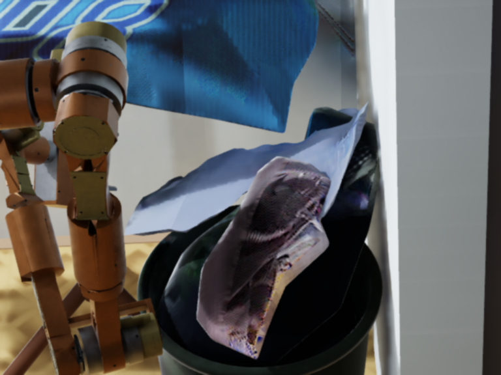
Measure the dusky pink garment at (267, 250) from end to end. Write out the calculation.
Physical span ≈ 31.3 cm
Edge pixels: (215, 341), (316, 168)
Span in pixels = √((316 − 215)² + (341 − 168)²) = 200 px
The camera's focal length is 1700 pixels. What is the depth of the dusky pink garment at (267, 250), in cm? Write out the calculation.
Distance from the camera = focal length × physical span ÷ span in pixels = 1700 × 31.3 ÷ 200 = 266.1 cm
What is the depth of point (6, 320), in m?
3.49
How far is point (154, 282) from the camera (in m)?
2.79
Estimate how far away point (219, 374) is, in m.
2.60
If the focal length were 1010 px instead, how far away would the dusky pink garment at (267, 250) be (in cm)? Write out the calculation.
Distance from the camera = focal length × physical span ÷ span in pixels = 1010 × 31.3 ÷ 200 = 158.1 cm
